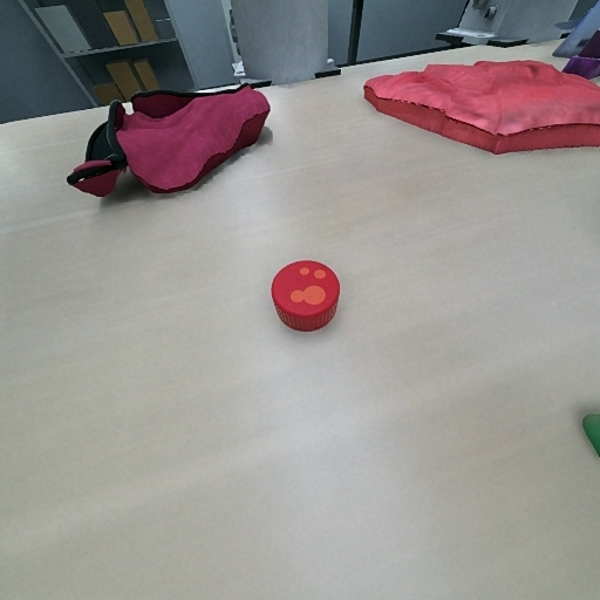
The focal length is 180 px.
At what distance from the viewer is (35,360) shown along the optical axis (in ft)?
0.270

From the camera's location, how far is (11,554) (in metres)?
0.052

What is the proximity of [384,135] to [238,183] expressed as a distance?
153mm

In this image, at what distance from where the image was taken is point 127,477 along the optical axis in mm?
60

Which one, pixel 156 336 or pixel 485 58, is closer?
pixel 156 336

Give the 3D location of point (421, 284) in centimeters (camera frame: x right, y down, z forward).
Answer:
(6.0, -0.8, 9.1)

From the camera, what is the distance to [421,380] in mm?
69

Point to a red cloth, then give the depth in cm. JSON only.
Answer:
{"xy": [504, 97], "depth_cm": 14.8}

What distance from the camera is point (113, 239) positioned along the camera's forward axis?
12.3 cm

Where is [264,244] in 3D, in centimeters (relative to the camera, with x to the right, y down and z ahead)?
(-2.2, -3.4, 11.2)

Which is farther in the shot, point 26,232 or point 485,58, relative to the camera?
point 485,58

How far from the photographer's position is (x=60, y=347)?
3.34 inches

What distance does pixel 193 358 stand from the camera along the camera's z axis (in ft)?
0.258

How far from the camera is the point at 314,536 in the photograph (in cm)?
5.1

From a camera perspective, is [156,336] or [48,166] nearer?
[156,336]

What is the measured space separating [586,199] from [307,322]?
0.640 ft

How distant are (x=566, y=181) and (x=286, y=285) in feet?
0.686

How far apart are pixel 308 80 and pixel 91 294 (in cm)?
44.5
